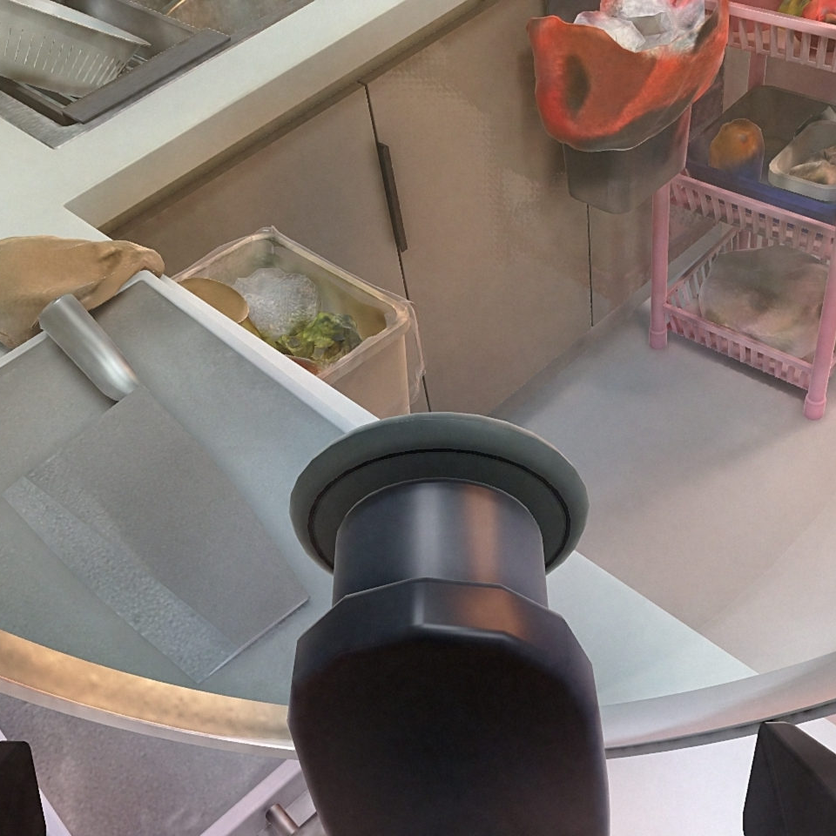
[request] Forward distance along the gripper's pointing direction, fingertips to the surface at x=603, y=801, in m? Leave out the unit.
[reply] 0.026
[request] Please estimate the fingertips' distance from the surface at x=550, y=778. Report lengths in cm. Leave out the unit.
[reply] 3.9
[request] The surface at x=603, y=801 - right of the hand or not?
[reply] Yes.
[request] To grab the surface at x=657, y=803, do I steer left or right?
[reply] right
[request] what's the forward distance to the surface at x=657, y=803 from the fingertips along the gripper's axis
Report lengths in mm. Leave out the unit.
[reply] 289
